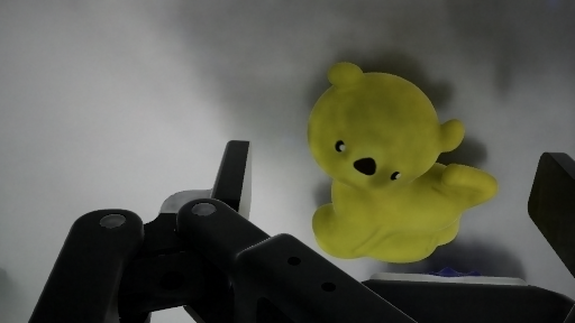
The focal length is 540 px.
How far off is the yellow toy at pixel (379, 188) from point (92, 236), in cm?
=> 11.3 centimetres
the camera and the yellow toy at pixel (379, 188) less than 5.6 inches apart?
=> no
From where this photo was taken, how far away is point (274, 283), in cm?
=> 9.1 centimetres
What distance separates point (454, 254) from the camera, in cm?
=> 26.7 centimetres
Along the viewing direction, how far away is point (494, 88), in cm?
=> 20.7 centimetres
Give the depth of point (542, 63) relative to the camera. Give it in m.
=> 0.200 metres
